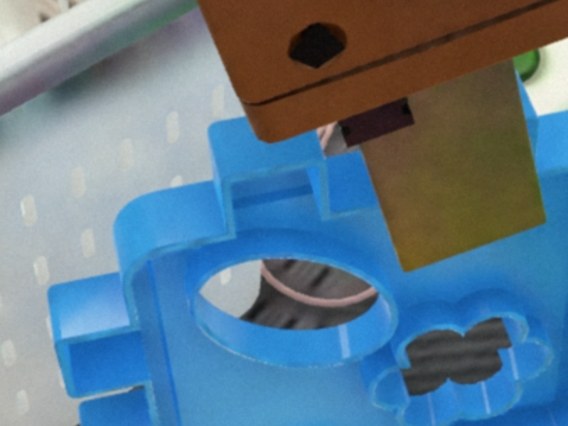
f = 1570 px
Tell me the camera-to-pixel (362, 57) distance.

14.3 cm

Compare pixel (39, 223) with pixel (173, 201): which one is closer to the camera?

Pixel (173, 201)

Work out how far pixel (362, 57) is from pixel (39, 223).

18.6 cm

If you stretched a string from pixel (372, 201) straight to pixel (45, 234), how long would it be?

8.2 cm

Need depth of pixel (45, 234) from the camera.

32.3 cm

